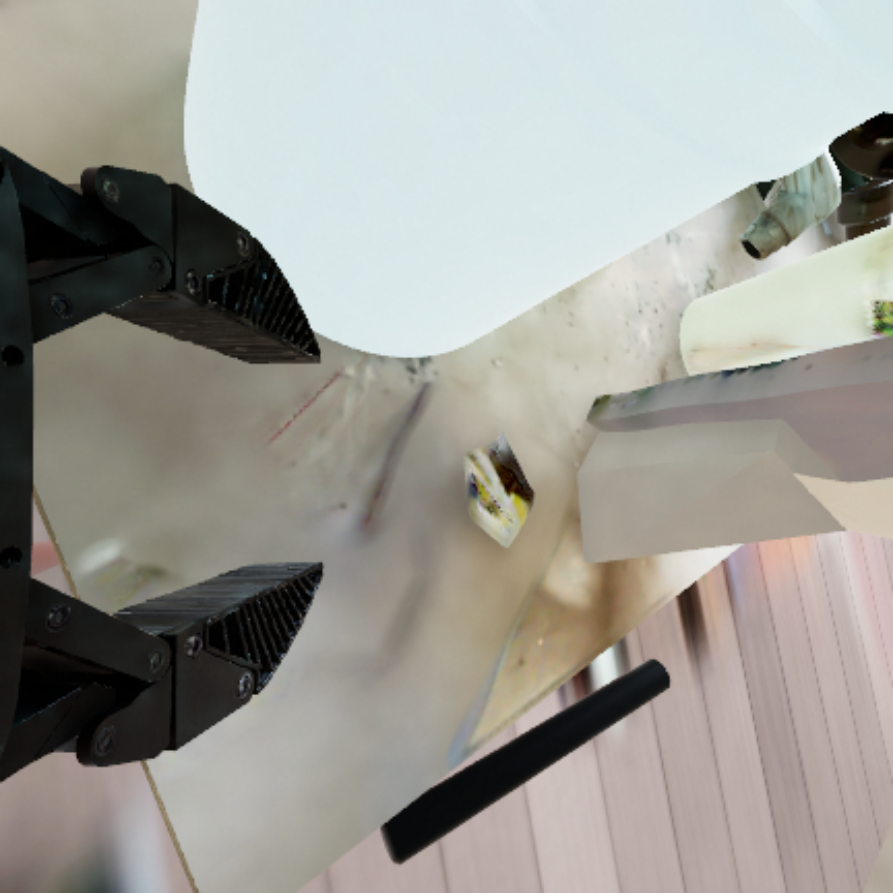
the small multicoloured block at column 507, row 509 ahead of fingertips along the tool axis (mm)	97
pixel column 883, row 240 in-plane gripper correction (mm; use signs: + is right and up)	263, 117
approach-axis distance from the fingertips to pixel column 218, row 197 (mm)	6
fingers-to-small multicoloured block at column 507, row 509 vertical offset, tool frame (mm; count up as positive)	-24
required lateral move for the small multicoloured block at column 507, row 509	right
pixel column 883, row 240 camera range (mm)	283
